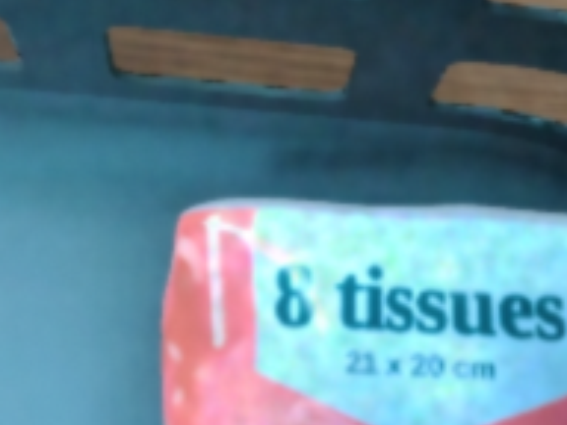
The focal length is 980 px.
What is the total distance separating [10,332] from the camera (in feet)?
0.415

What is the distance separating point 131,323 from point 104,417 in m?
0.012

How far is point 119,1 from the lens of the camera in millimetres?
94

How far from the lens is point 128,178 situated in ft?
0.422

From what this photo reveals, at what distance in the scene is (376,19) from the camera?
93 mm

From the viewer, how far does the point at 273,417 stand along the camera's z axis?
9.8 centimetres

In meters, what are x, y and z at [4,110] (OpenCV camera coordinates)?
(-0.033, -0.012, 0.120)

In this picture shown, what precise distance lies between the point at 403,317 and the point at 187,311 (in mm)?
22

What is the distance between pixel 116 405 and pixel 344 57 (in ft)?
0.233

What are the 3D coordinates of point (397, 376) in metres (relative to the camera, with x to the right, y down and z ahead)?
(0.011, 0.016, 0.096)

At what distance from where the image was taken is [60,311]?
0.128 meters

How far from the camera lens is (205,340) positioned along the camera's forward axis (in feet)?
0.332

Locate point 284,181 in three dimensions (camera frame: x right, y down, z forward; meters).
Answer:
(0.000, -0.004, 0.129)

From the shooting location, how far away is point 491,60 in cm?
9.9

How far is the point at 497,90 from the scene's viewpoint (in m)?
0.166

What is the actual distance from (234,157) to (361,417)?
1.70 inches
